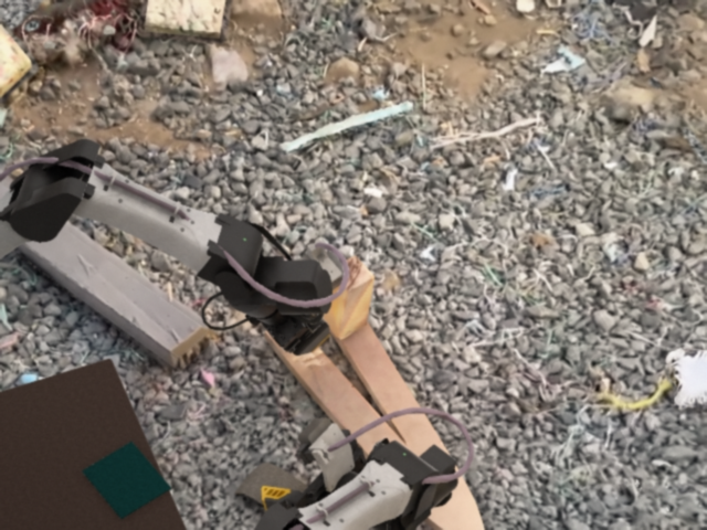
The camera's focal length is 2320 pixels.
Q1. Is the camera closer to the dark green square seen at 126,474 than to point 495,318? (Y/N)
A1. Y.

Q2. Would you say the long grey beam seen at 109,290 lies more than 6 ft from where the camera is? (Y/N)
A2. Y.

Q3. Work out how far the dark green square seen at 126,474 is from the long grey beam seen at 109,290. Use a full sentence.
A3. The Euclidean distance from the dark green square seen at 126,474 to the long grey beam seen at 109,290 measures 1.9 ft.

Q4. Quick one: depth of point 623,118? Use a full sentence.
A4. In this image, the depth of point 623,118 is roughly 11.5 ft.

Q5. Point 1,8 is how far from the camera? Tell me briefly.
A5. The distance from the camera to point 1,8 is 11.7 ft.

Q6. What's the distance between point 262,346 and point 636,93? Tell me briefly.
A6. The 3D distance between point 262,346 and point 636,93 comes to 2.5 ft.

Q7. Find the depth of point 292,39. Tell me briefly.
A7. The z-distance from the camera to point 292,39 is 11.7 ft.

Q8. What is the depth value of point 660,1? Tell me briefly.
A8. Point 660,1 sits 12.1 ft from the camera.

